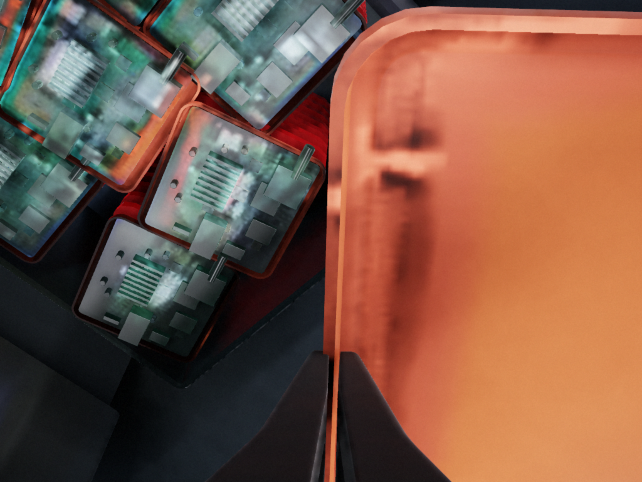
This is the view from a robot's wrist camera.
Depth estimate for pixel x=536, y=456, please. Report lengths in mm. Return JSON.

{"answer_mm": 136}

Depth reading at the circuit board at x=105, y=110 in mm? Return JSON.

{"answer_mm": 513}

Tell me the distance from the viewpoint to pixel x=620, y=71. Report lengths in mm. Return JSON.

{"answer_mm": 94}

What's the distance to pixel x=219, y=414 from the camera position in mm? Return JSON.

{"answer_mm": 1285}

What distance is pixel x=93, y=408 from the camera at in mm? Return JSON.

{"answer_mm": 959}

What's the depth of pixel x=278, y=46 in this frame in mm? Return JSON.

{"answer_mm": 487}

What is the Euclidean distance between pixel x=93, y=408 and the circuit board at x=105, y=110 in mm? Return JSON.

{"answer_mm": 596}

